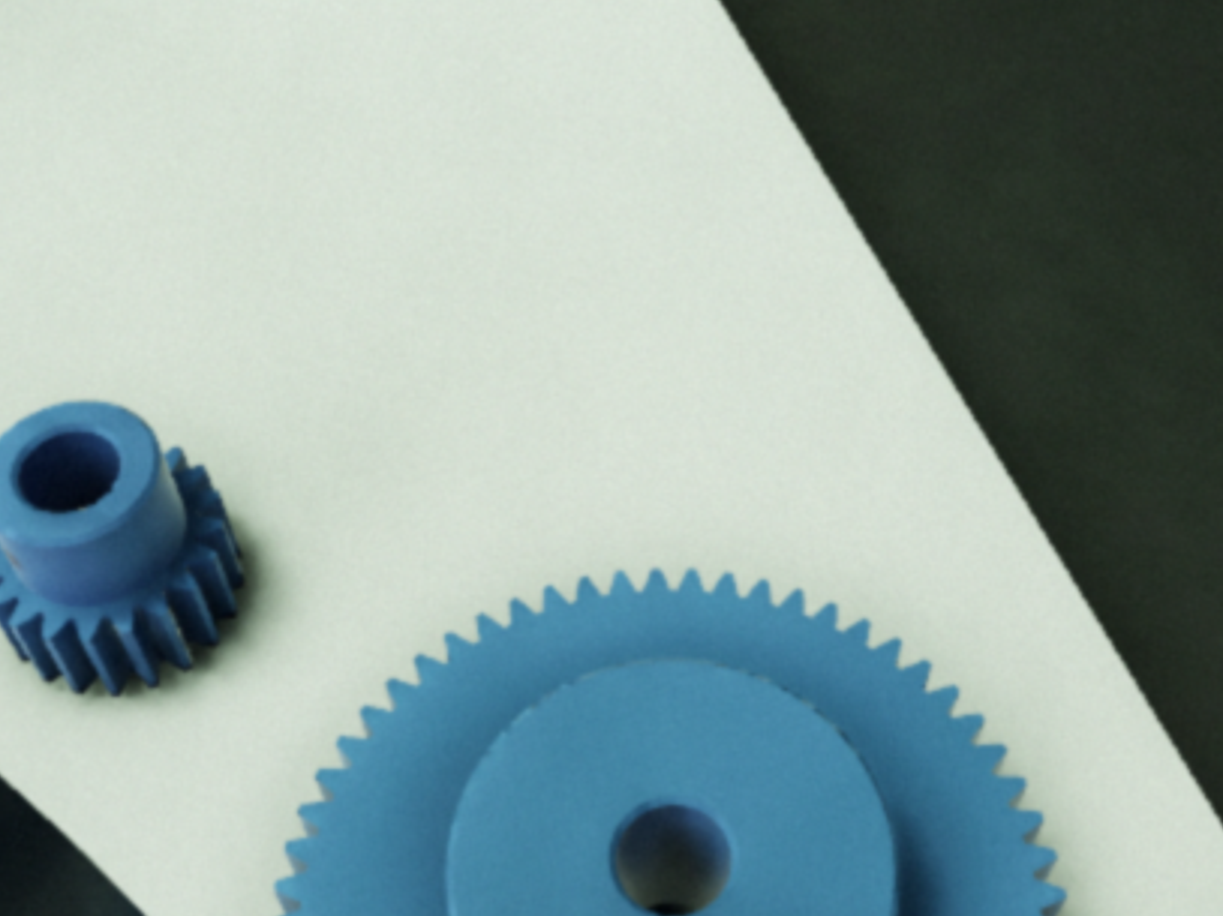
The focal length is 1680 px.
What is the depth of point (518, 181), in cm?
19.2
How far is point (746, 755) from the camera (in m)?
0.128
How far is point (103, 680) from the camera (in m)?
0.150
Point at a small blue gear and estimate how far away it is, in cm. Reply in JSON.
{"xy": [115, 572], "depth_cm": 14.3}
